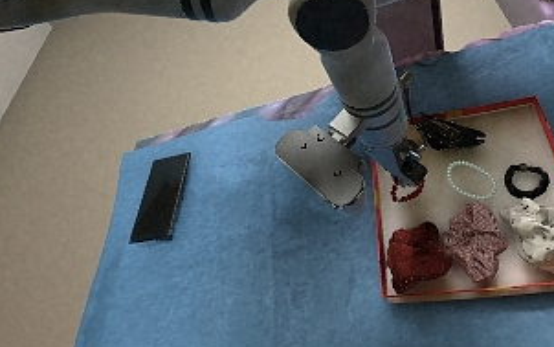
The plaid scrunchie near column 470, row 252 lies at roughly seventeen inches from the camera.
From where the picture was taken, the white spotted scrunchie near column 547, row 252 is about fourteen inches away.
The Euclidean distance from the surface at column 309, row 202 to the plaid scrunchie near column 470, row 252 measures ten inches.
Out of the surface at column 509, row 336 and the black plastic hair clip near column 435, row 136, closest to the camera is the surface at column 509, row 336.
